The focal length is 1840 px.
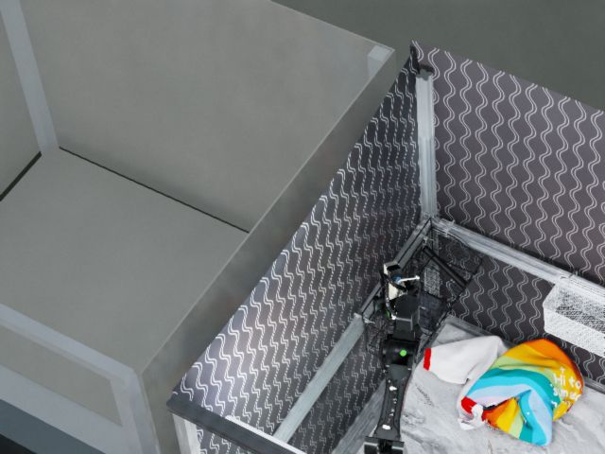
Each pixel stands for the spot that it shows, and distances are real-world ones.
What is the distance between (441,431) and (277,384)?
2.297ft

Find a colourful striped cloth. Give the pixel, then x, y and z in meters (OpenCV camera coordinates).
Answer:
(531,396), at (0.586, 0.434, 4.712)

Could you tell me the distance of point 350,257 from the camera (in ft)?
14.108

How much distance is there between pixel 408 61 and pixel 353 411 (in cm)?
102.8

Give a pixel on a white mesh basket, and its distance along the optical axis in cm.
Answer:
(556,288), 452.4 cm

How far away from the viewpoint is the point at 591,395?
15.681 feet

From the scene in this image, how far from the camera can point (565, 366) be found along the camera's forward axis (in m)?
4.749

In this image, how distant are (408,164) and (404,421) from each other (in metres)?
0.734

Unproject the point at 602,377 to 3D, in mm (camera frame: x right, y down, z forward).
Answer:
(784, 394, 4812)

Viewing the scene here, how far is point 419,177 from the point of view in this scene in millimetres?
4560

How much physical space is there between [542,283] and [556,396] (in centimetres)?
29.5

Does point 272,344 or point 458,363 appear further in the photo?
point 458,363

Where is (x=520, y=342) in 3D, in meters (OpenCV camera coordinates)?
(0.581, 0.309, 4.910)

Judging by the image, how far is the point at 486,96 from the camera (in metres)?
4.265

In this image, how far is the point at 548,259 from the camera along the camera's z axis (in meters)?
4.591

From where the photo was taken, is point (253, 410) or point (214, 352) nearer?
point (214, 352)

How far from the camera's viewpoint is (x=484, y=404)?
4732 millimetres

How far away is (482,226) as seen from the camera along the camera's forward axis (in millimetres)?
4635

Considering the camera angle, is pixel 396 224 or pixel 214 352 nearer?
pixel 214 352
